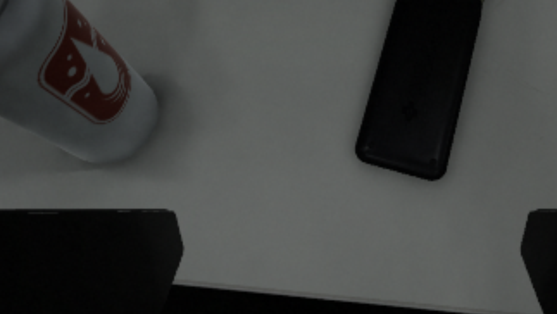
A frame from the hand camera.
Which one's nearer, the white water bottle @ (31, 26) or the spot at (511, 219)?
Closer: the white water bottle @ (31, 26)
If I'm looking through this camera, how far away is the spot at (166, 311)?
The spot at (166, 311) sits about 1169 millimetres away.
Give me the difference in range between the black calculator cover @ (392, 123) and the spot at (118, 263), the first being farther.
372 millimetres behind.
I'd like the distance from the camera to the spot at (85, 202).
I'd estimate 488 millimetres.
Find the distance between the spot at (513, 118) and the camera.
Roughly 460 millimetres from the viewpoint.
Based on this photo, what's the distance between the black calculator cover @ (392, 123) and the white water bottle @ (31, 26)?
About 289 millimetres, straight-line.
